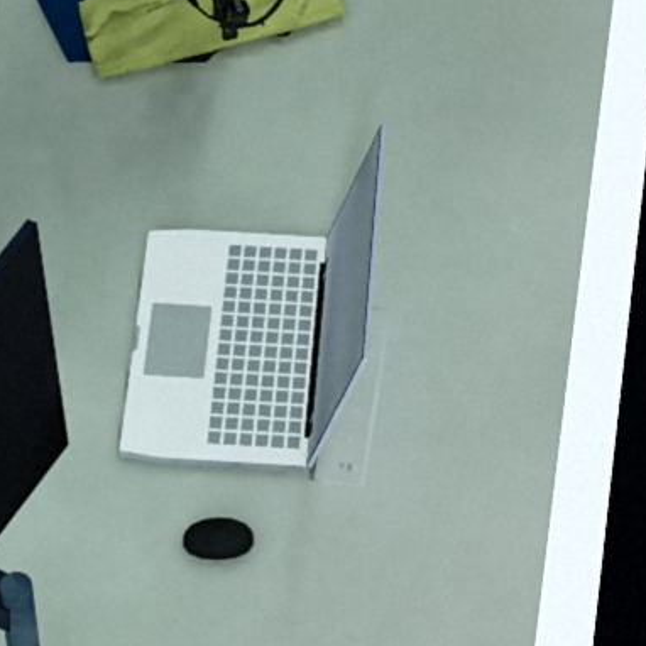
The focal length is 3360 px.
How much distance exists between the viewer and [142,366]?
444.1 centimetres

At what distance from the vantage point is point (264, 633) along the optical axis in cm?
419.5

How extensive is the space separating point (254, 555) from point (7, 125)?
32.19 inches

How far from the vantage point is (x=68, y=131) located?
472.6 cm

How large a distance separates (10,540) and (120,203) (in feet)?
1.908

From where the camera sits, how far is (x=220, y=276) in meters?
4.540

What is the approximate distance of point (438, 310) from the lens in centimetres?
452.6

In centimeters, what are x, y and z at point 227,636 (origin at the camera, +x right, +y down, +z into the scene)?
(-11.9, 39.2, 419.1)

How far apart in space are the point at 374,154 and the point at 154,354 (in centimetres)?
39.6

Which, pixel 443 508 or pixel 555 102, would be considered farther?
pixel 555 102

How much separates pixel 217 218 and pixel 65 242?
0.695 feet

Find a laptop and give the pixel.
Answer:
(225, 306)

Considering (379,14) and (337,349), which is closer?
(337,349)

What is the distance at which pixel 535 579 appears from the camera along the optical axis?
424.9 cm

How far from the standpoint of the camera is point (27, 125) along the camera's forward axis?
4.731 m

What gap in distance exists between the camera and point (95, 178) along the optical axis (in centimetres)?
467.0

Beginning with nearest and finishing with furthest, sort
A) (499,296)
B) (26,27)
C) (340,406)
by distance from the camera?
(340,406), (499,296), (26,27)

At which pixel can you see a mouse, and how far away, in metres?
(220, 538), 4.250 metres

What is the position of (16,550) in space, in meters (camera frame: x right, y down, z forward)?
(-0.390, 0.289, 4.272)
